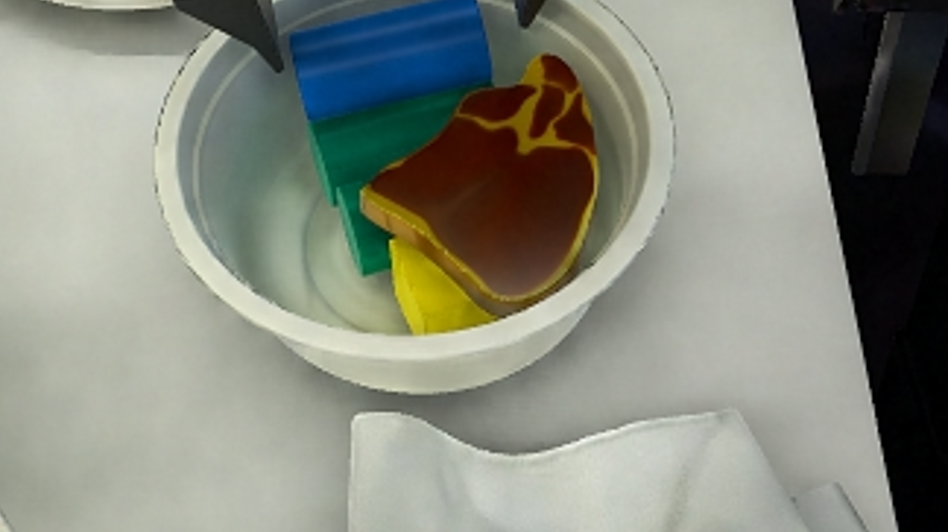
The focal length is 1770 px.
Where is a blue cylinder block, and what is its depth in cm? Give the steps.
Pixel: (457, 42)
Edges: (295, 78), (485, 35)
Apparent size = √((485 - 295)² + (78 - 35)²) = 195 px
True size ≈ 6.0 cm
Distance from the camera = focal length × true size / apparent size = 1770 × 6.0 / 195 = 54.5 cm
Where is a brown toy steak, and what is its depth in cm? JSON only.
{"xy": [498, 247], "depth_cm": 51.1}
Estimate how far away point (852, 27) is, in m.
1.577
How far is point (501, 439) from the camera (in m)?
0.525
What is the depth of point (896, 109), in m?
0.575
